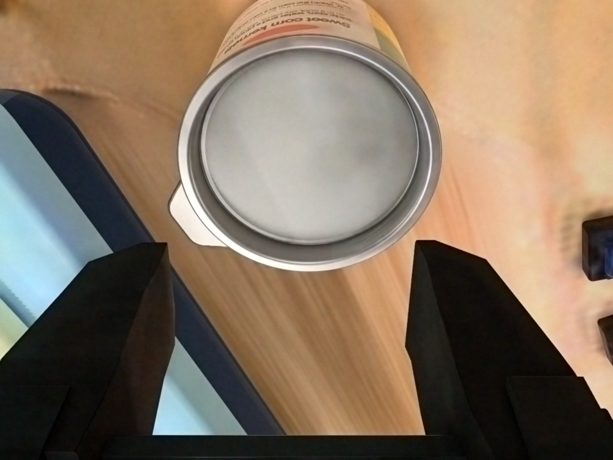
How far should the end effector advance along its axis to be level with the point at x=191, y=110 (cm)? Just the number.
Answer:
3.0
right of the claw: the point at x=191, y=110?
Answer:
No.
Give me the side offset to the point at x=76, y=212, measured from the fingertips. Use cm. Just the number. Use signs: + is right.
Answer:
-4.7
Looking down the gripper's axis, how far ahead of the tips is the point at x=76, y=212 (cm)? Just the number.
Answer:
1.4
